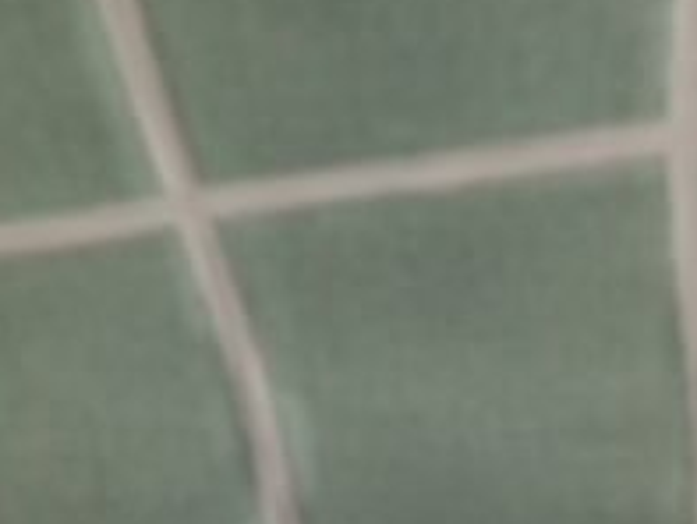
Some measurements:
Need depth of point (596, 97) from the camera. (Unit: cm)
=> 9.5 centimetres.
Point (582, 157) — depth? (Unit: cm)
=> 9.7 centimetres.
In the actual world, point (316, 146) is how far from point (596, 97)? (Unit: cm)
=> 2.0 centimetres.
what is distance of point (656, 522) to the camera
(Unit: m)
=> 0.116 metres.
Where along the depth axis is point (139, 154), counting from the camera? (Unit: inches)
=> 3.7 inches.
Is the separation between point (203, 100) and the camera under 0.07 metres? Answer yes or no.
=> No.
